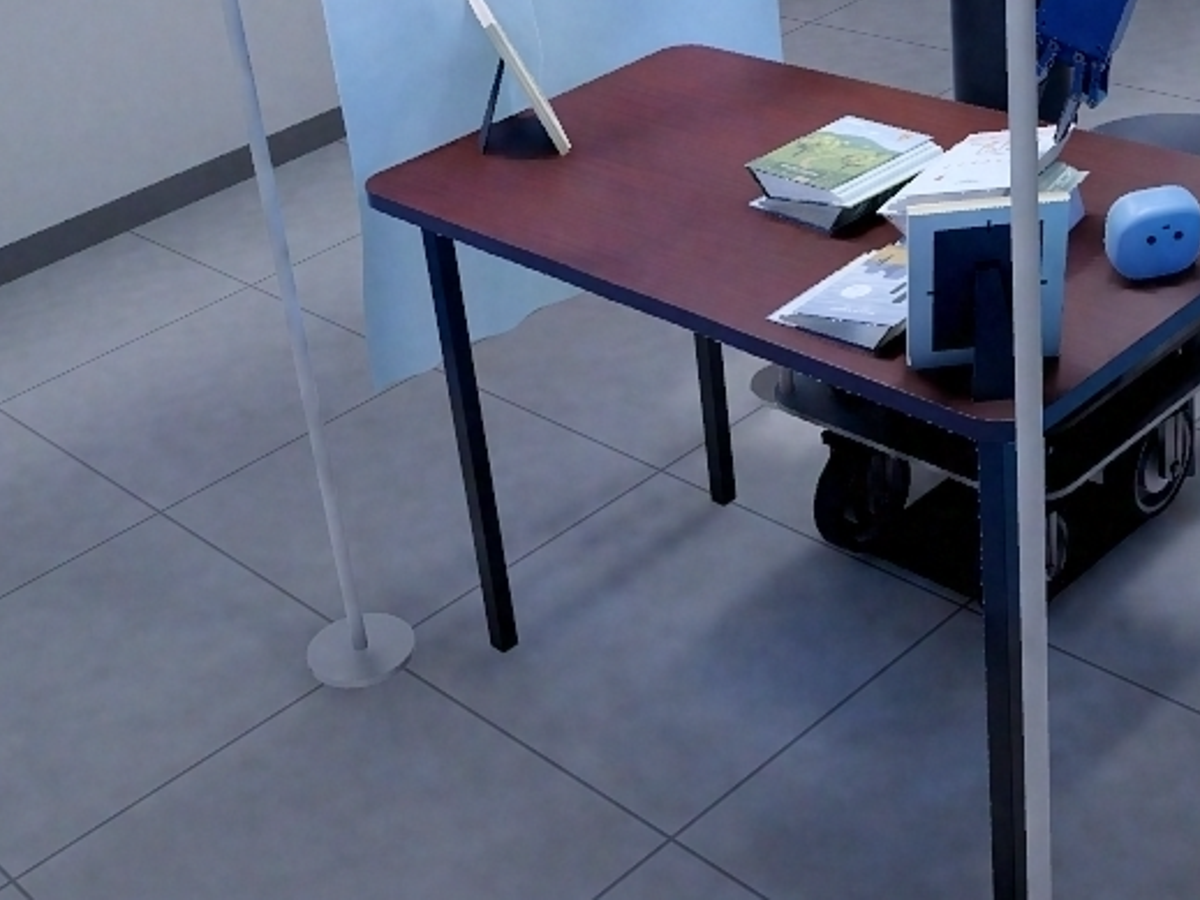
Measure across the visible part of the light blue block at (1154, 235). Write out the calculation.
Physical size ~ 9.6 cm
Edges: (1154, 187), (1154, 277)
Size in pixels = 277 - 187 = 90 px
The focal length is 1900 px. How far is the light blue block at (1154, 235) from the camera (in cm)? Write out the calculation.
Distance from the camera = focal length * physical size / size in pixels = 1900 * 9.6 / 90 = 202.7 cm
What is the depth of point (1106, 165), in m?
2.222
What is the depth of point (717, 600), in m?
2.787
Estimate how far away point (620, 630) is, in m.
2.752
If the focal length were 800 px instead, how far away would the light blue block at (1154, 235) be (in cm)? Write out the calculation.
Distance from the camera = focal length * physical size / size in pixels = 800 * 9.6 / 90 = 85.3 cm
